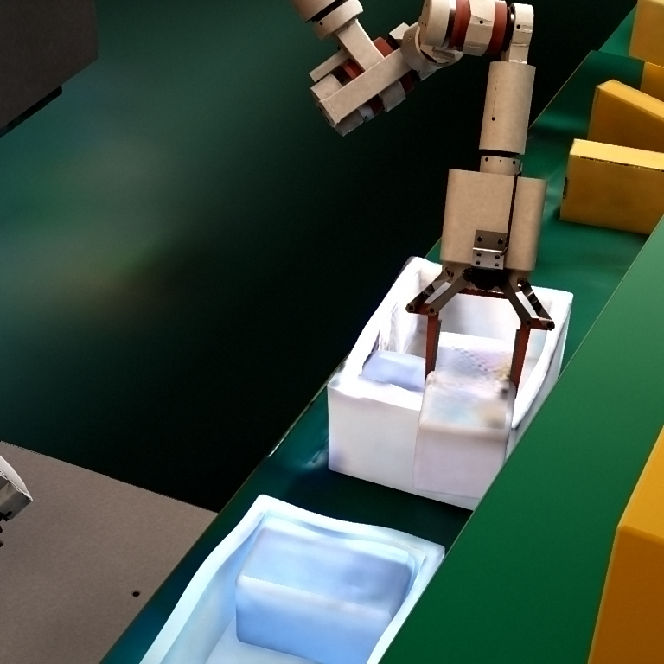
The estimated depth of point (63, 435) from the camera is 2.65 m.
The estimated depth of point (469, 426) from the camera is 1.13 m.
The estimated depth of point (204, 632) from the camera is 1.20 m.
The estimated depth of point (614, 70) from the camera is 2.34 m.
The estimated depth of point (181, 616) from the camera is 1.15 m.
